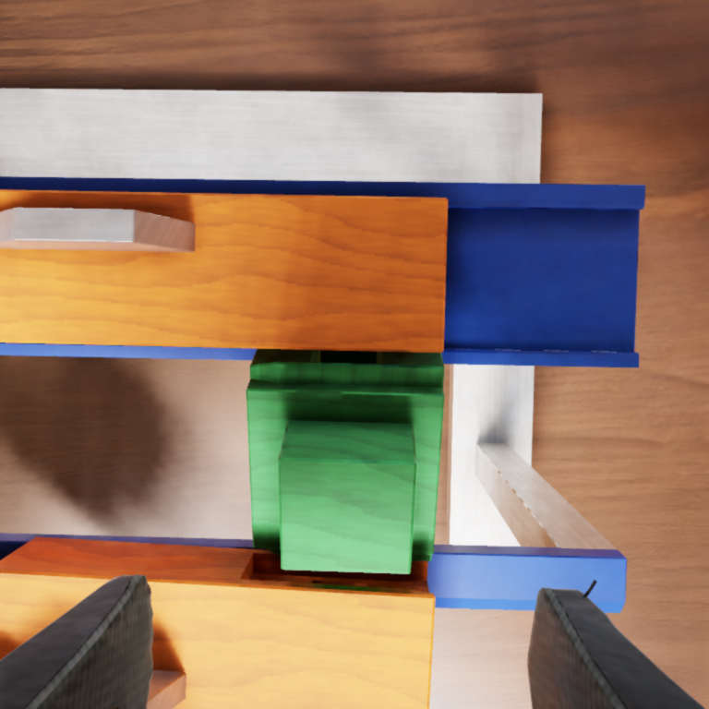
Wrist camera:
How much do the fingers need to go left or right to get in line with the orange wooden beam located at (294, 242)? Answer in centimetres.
1.0 cm to the left

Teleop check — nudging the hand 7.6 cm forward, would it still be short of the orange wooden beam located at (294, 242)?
no

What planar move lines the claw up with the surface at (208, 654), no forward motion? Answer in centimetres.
2.4 cm to the left; 3.4 cm down

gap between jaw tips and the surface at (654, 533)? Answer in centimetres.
24.2 cm

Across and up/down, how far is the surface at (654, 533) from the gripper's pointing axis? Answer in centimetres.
11.6 cm to the right; 12.4 cm down

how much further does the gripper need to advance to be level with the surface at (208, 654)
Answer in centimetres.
2.6 cm

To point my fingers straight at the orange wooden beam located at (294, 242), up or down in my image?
up

